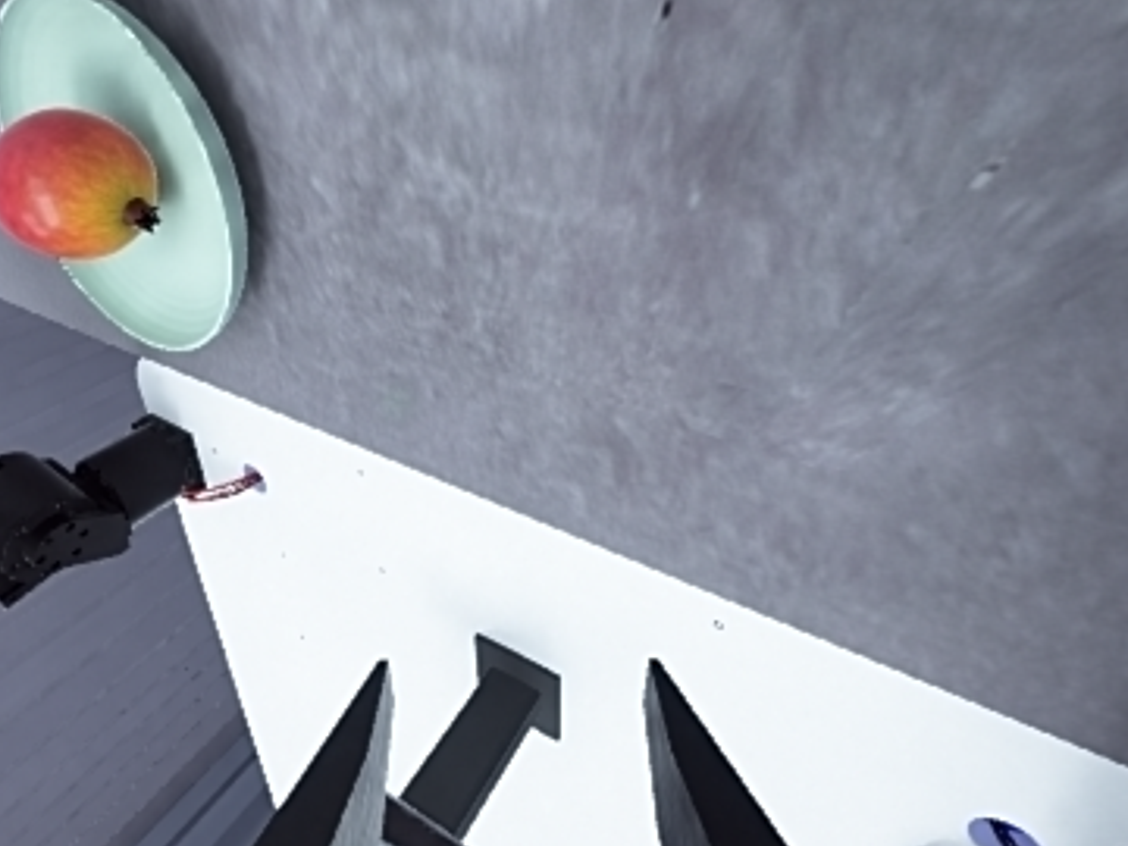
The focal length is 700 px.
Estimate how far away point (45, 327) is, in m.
1.453
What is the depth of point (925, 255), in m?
0.213
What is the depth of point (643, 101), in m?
0.239
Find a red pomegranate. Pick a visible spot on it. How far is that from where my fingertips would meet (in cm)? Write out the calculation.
Where the fingertips would meet: pixel (518, 688), depth ≈ 10.2 cm
Red pomegranate: pixel (42, 167), depth ≈ 33.4 cm
Ahead = object depth - fingertip depth = 33.4 - 10.2 = 23.2 cm
Right of the fingertips ≈ -22.7 cm
Down from the fingertips ≈ -13.1 cm
Straight-line distance = √(ahead² + right² + down²) = √(23.2² + (-22.7)² + (-13.1)²) = 35.0 cm
